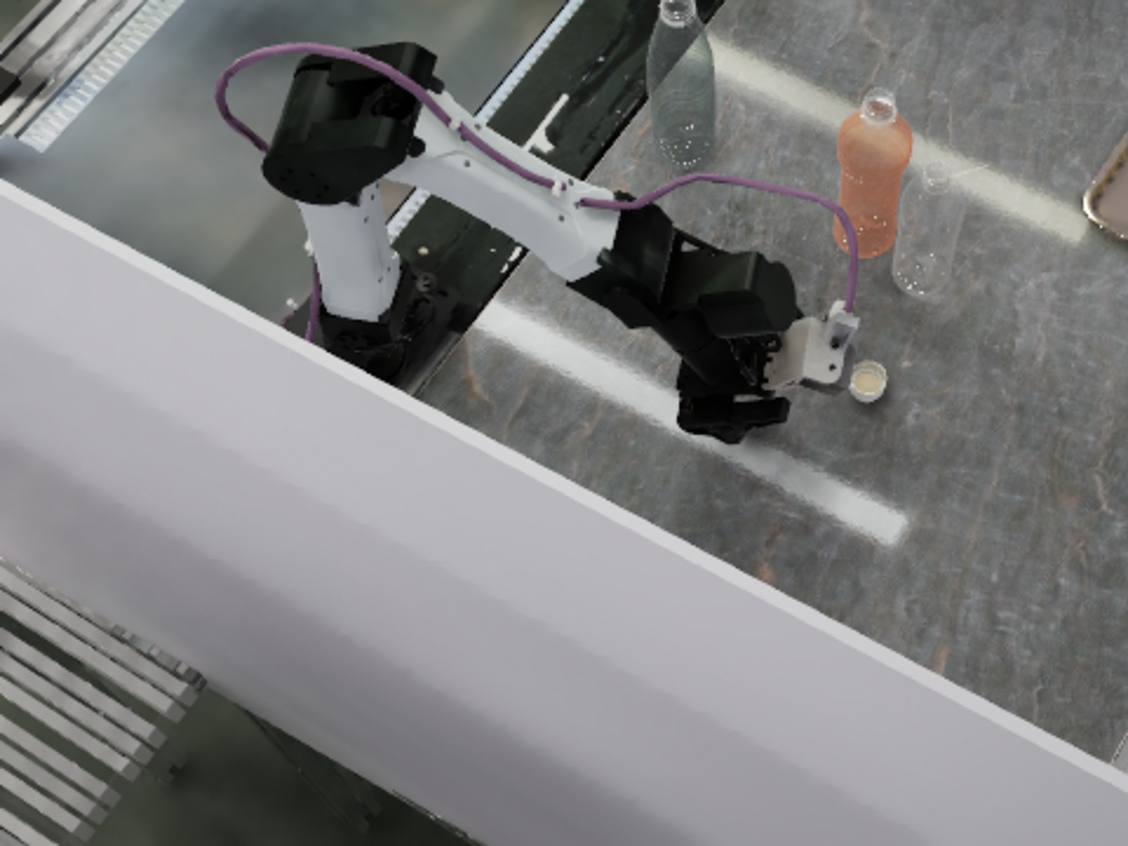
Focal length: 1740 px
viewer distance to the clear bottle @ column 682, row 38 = 1.56 metres.
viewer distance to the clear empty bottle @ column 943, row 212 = 1.54 metres.
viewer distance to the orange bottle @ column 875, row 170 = 1.53 metres.
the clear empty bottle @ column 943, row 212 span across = 0.05 metres.
